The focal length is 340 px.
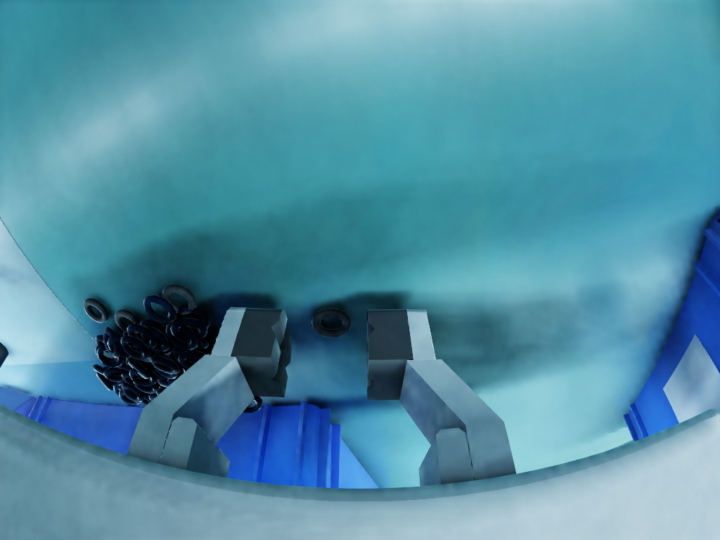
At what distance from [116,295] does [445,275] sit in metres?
0.10

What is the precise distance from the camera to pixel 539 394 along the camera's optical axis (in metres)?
0.13

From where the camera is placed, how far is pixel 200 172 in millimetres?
68

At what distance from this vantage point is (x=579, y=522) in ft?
0.10

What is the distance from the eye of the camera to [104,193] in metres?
0.07

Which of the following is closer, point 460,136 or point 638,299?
point 460,136

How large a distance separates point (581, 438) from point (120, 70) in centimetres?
29.5

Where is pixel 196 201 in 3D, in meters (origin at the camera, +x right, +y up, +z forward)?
(-0.039, 0.016, 0.073)

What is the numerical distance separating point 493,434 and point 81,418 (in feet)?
0.70

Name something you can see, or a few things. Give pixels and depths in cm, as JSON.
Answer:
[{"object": "black ring", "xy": [316, 323], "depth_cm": 9.4}]

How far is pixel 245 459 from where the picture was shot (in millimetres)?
110

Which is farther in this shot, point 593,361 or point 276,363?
point 593,361

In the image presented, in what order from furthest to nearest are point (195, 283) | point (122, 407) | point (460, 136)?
point (122, 407) > point (195, 283) > point (460, 136)

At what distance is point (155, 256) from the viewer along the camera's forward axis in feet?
0.27

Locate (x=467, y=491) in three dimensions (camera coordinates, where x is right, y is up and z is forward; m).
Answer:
(0.016, -0.032, 0.040)

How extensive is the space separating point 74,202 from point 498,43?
112 mm

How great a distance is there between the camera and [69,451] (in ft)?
0.12

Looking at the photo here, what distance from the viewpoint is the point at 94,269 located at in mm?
85
